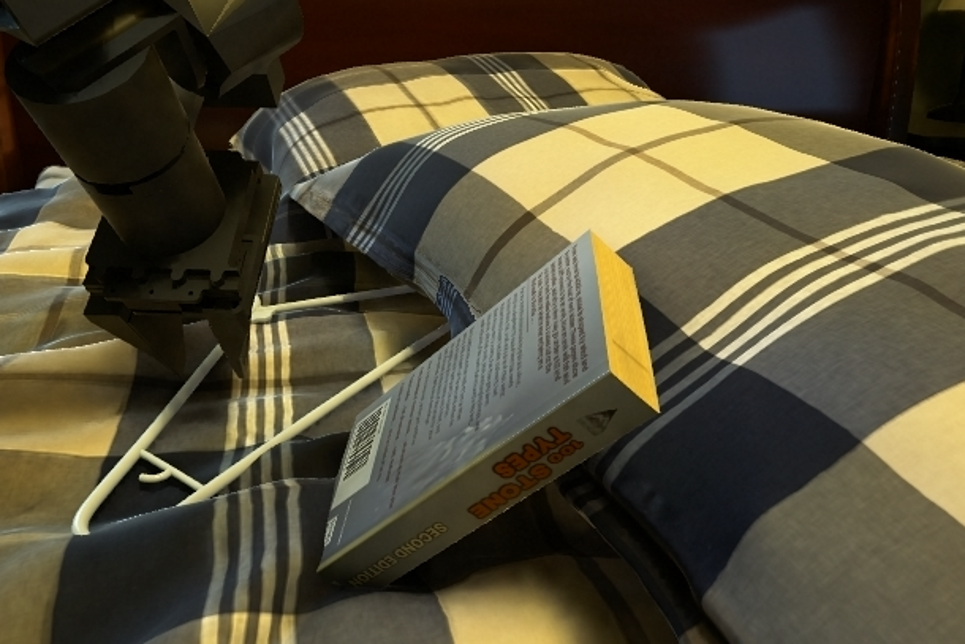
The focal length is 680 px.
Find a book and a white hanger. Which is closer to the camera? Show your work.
Book: at (570, 369), depth ≈ 24.0 cm
White hanger: at (198, 375), depth ≈ 43.7 cm
Compare the depths: 24.0 < 43.7
Closer: book
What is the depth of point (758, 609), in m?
0.197
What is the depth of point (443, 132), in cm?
53.5
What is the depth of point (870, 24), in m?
1.309
